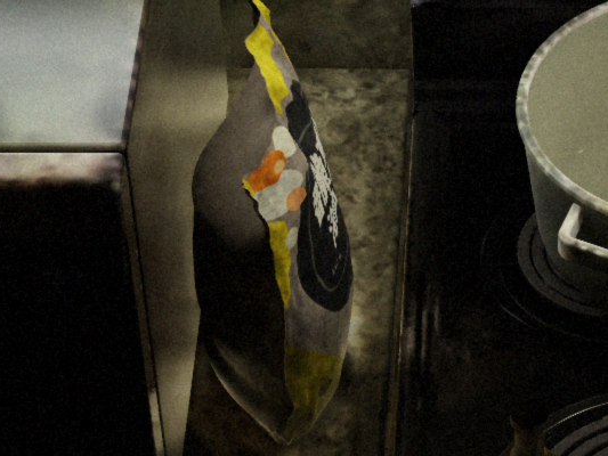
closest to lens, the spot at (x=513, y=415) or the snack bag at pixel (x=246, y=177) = The spot at (x=513, y=415)
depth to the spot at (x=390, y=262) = 2.12 m
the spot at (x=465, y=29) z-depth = 2.10 m
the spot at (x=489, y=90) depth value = 2.13 m
